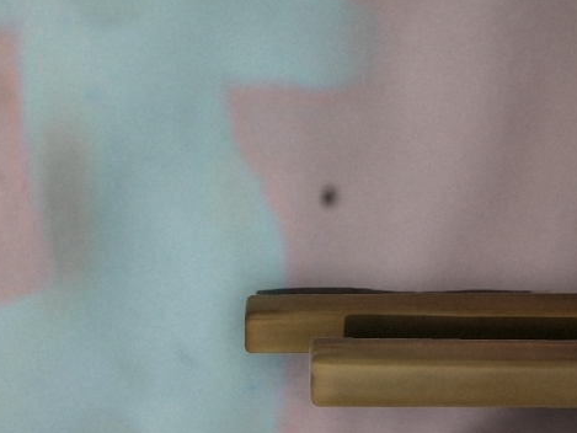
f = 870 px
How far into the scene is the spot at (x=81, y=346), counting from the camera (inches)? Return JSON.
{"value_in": 5.1}
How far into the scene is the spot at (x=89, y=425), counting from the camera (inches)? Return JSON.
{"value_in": 5.2}
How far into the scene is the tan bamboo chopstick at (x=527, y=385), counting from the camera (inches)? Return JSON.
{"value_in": 4.2}
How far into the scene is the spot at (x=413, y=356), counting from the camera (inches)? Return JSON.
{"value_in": 4.2}
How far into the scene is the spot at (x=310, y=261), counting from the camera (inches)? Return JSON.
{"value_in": 5.0}
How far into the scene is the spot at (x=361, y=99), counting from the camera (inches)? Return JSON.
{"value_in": 4.7}
